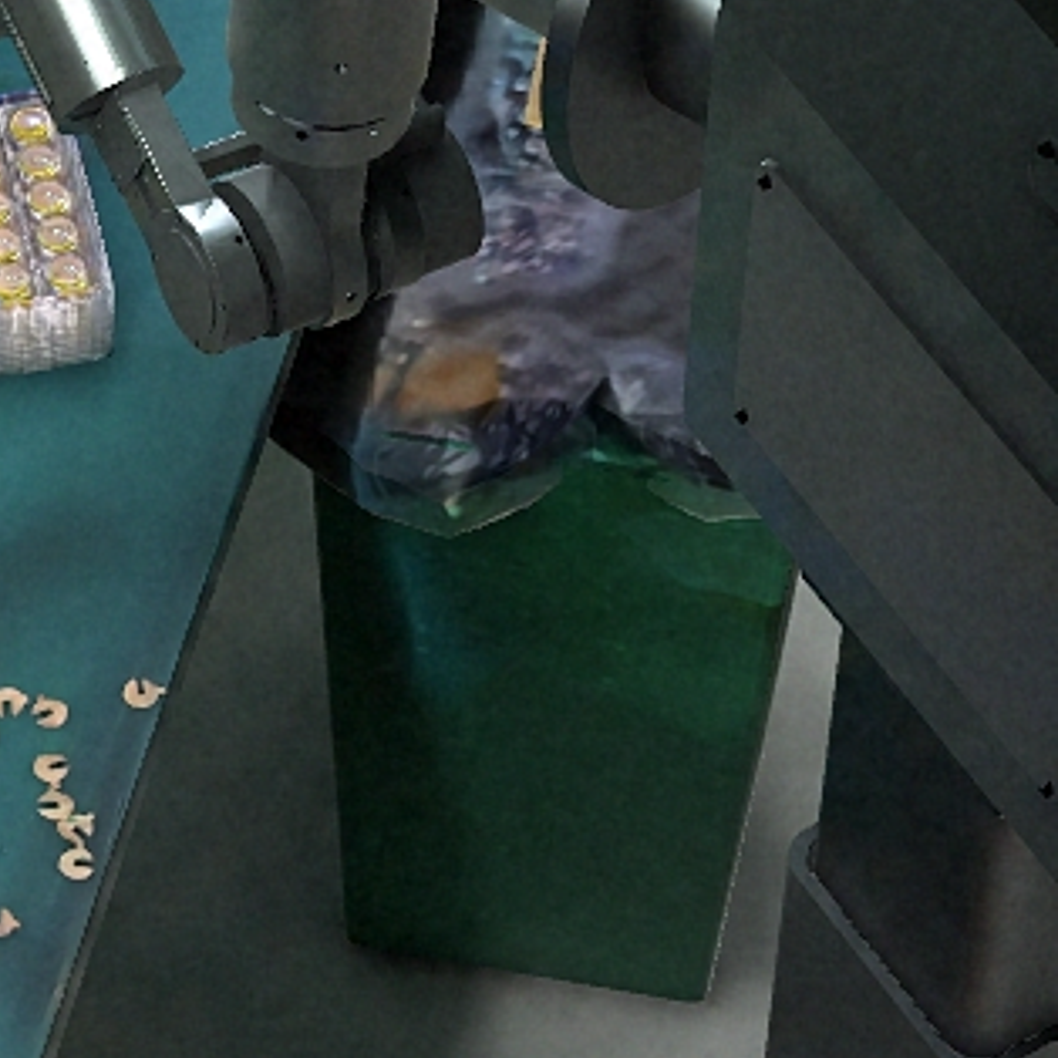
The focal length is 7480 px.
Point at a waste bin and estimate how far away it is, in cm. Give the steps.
Location: (567, 817)
Opposite edges: (327, 676), (760, 751)
Span in pixels = sqrt((760 - 327)^2 + (751 - 676)^2) = 439 px
Physical span ≈ 25.6 cm
Depth = focal length * physical span / span in pixels = 7480 * 25.6 / 439 = 436.2 cm
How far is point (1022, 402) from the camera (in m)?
2.940
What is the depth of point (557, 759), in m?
4.396
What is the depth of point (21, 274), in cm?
395.9
